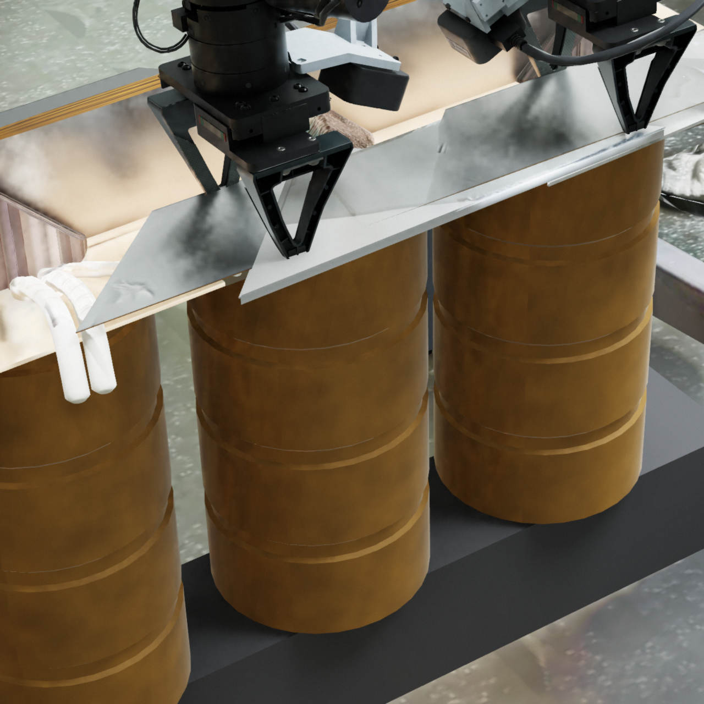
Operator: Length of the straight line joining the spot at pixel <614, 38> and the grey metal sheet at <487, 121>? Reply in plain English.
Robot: 0.12 metres
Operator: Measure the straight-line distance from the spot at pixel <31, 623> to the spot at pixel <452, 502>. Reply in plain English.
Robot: Close to 0.43 metres.
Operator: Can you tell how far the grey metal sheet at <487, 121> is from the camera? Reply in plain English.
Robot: Maybe 1.34 metres.
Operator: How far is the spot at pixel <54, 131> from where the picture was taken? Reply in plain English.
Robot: Looks like 1.26 metres.
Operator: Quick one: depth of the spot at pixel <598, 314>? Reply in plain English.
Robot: Depth: 1.55 metres.
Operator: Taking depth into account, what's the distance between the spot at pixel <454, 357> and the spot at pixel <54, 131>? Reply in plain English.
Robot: About 0.46 metres, straight-line.
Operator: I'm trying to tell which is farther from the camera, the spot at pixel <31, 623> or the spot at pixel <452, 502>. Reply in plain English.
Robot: The spot at pixel <452, 502> is further.
